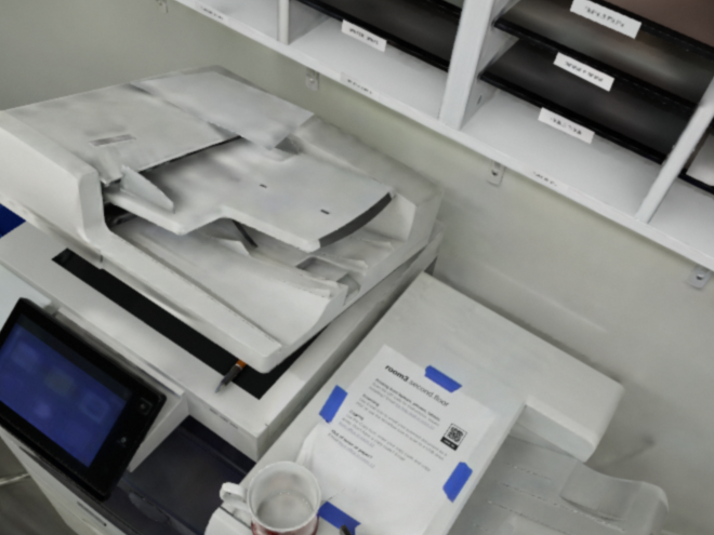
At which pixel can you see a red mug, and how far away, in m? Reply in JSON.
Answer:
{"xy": [282, 491], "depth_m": 0.927}

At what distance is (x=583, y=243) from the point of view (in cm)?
123.4

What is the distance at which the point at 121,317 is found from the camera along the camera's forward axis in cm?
108.7

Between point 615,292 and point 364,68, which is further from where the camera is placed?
point 615,292

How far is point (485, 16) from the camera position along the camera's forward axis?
739 millimetres

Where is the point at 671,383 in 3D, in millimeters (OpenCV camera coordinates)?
(613, 227, 1305)

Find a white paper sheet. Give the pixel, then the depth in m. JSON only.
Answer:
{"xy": [407, 495], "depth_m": 0.948}

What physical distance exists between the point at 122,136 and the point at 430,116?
0.454 m

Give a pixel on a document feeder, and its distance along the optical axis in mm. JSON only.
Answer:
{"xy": [118, 152], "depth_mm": 991}

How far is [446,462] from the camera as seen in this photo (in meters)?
0.986

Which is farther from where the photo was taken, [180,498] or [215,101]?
[215,101]

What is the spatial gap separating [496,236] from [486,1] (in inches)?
26.32

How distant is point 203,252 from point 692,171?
671mm

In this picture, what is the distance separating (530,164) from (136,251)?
1.749ft

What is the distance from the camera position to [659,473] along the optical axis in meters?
1.480

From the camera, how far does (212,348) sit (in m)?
1.063

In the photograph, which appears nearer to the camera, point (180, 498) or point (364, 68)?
point (364, 68)

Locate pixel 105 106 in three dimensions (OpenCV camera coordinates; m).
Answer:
(-0.380, -0.241, 1.079)

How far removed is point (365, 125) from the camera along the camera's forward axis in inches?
54.21

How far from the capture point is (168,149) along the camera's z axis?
103.9cm
